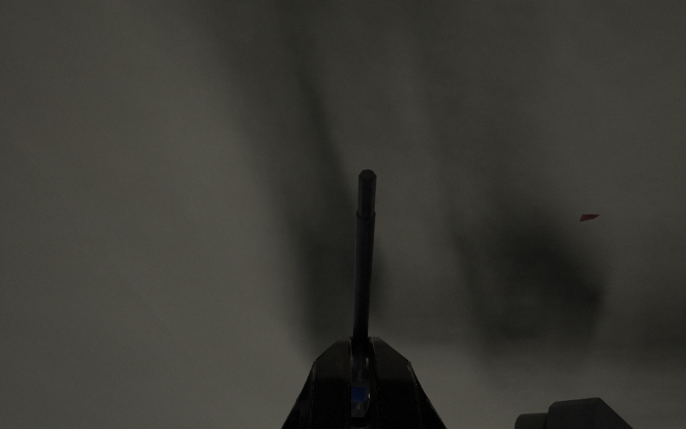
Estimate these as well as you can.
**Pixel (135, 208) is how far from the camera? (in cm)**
27.0cm

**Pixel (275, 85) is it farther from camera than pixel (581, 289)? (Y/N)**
N

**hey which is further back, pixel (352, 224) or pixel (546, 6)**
pixel (352, 224)

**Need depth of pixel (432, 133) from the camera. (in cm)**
19.9cm

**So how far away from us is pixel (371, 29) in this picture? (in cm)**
17.3cm

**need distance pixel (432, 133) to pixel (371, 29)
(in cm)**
4.3cm

